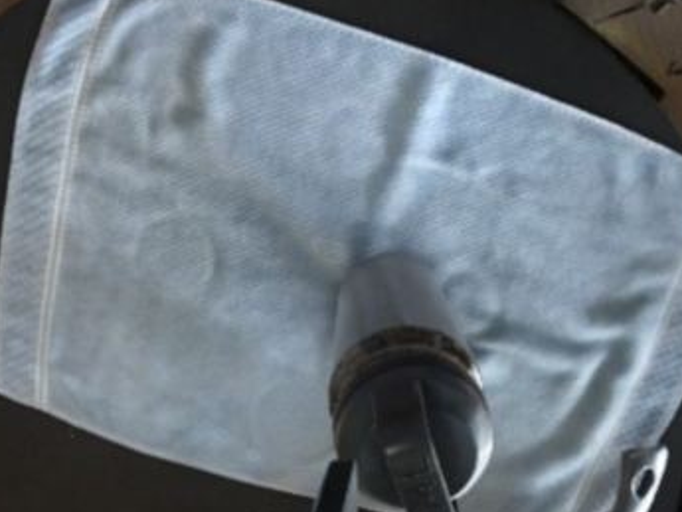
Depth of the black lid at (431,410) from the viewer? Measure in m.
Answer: Roughly 0.26m from the viewpoint.
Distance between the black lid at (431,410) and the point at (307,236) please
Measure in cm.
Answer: Estimated: 26cm.
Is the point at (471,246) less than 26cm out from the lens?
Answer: nope
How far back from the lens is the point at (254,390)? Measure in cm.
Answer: That's 53cm.
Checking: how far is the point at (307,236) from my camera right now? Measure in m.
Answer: Maybe 0.49m.
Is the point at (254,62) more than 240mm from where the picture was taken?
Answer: yep
